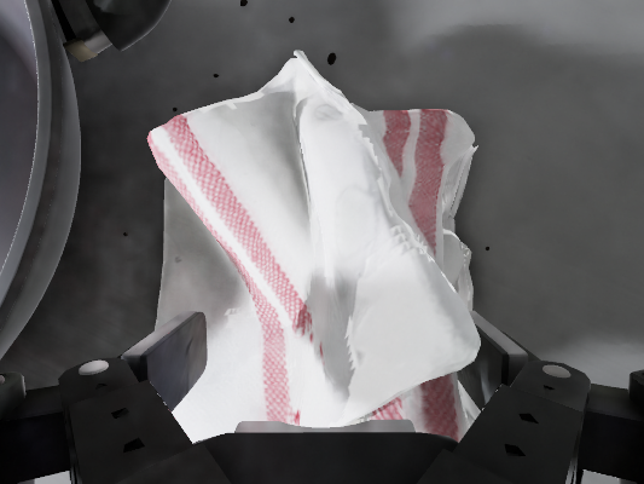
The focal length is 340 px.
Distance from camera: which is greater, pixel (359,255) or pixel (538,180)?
pixel (538,180)
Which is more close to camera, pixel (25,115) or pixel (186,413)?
pixel (186,413)
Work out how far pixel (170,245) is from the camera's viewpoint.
approximately 6 in
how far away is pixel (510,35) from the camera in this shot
approximately 7 in
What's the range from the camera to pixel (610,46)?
approximately 7 in
